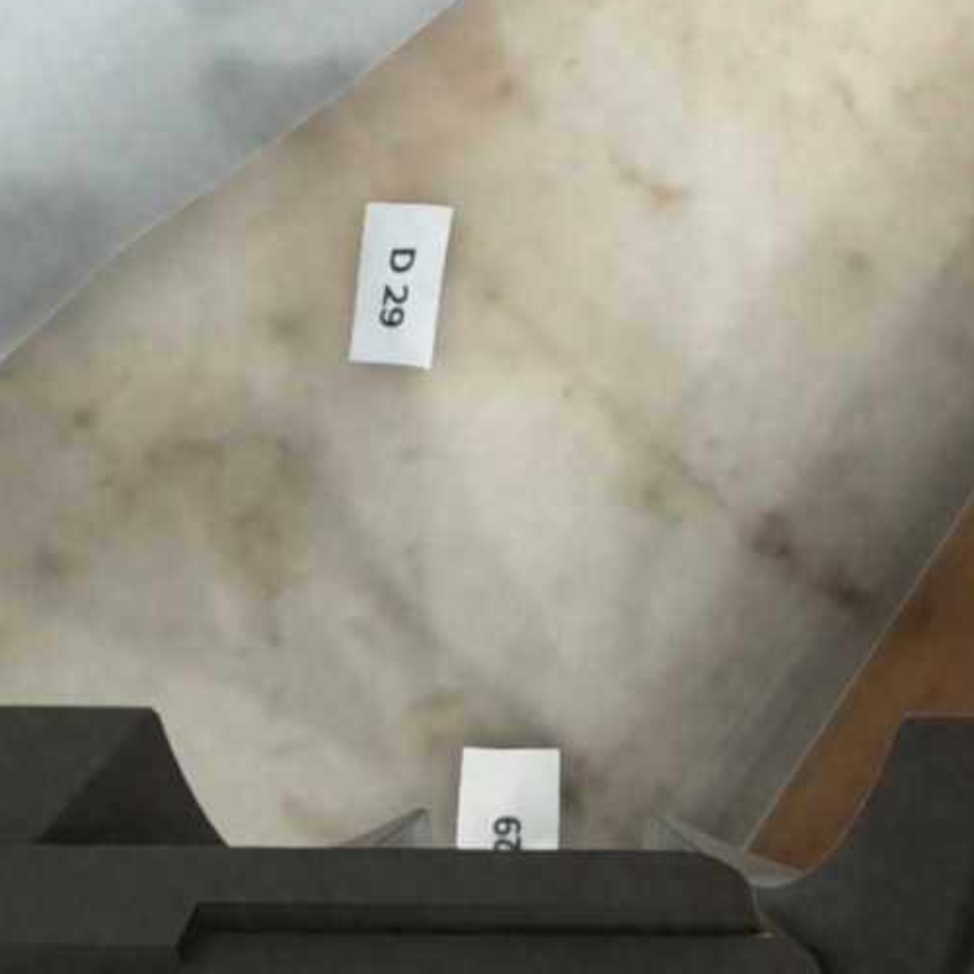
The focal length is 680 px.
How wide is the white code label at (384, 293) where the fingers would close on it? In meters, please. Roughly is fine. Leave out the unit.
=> 0.02
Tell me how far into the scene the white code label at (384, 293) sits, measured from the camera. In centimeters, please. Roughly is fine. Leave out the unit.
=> 15
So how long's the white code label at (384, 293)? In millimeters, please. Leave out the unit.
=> 36
